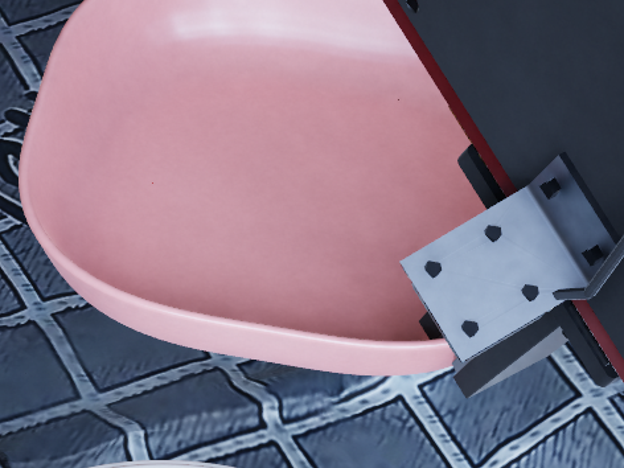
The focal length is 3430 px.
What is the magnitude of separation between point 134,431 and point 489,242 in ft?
0.83

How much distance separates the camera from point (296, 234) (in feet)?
2.99

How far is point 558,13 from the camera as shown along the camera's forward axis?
2.466ft

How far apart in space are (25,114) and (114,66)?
18.3 centimetres

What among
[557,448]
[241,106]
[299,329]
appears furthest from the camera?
[557,448]

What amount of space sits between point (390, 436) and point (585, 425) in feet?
0.19

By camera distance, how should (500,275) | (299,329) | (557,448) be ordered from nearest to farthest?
(500,275) < (299,329) < (557,448)

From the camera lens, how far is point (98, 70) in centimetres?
93.6

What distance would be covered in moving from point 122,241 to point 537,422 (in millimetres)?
178

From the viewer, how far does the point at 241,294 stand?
2.926ft

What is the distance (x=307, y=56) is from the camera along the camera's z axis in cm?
95.8

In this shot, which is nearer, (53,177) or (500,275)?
(500,275)

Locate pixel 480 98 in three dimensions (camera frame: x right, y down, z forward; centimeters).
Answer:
(3.9, -3.1, 78.9)

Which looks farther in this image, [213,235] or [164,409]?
[164,409]

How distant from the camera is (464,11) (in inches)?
30.71

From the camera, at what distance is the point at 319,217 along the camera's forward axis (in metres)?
0.92

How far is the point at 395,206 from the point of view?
0.92m

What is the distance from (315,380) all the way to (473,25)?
10.82 inches

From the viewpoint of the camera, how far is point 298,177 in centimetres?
92.6

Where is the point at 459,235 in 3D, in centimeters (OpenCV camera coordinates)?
(3.4, 0.0, 78.1)

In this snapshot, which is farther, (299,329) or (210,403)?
(210,403)

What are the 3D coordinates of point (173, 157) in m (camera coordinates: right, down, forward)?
(-0.037, -0.021, 0.928)

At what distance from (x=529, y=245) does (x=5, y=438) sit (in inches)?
11.02
